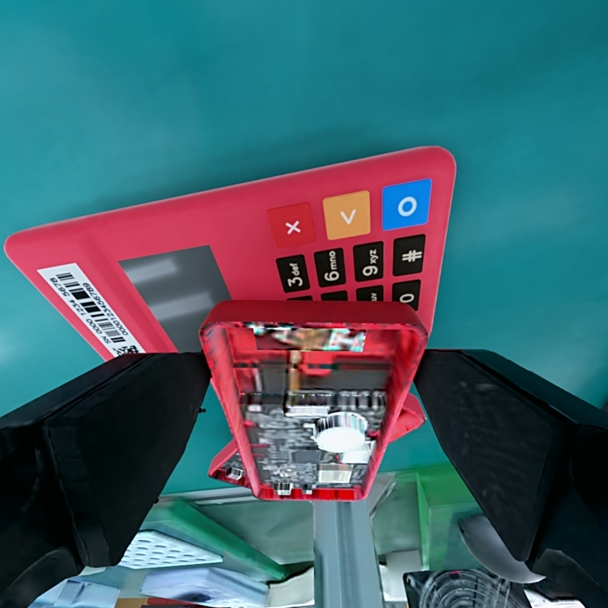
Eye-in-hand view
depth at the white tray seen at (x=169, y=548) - 26cm
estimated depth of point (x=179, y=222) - 6cm
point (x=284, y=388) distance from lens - 9cm
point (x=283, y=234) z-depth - 6cm
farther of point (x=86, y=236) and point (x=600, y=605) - Point (x=86, y=236)
